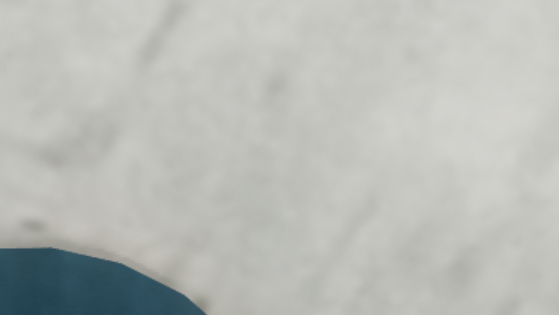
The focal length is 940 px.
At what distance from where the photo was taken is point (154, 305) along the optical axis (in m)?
0.86

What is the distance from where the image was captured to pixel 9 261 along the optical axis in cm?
86.4

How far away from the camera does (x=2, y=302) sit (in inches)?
29.88

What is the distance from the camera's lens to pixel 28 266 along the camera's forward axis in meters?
0.85

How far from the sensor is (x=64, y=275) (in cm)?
84.1

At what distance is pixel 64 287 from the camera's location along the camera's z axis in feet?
2.67

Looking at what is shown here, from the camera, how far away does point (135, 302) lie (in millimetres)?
839
